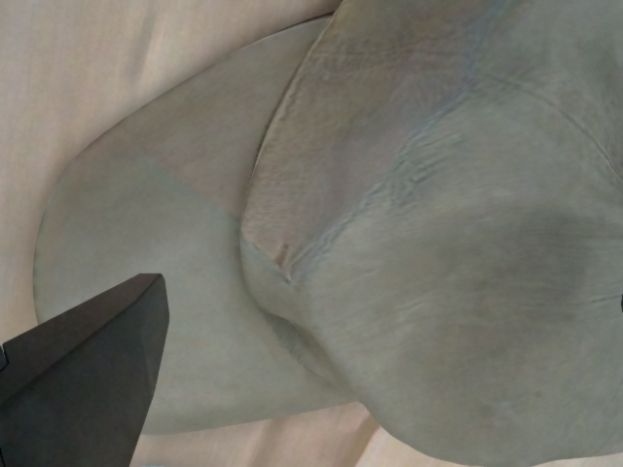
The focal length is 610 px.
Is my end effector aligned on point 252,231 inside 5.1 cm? Yes
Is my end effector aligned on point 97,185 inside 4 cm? No
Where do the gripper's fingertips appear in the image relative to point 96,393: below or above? Above
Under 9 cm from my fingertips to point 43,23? No
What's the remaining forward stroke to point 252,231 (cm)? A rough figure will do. 7 cm
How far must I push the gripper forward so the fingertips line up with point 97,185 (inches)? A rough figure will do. 4 in
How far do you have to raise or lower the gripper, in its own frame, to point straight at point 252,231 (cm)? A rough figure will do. 2 cm down
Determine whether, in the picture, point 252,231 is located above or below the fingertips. Above
